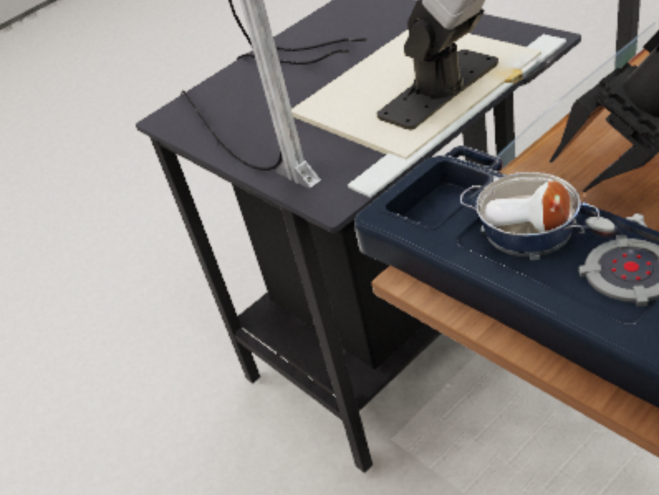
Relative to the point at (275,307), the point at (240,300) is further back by 1.0 feet.
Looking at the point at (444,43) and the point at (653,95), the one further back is the point at (444,43).
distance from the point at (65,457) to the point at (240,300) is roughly 1.8 feet
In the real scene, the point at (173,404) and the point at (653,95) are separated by 3.9 feet, point to point.
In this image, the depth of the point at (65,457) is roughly 5.3 feet.
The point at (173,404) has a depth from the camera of 5.5 feet.
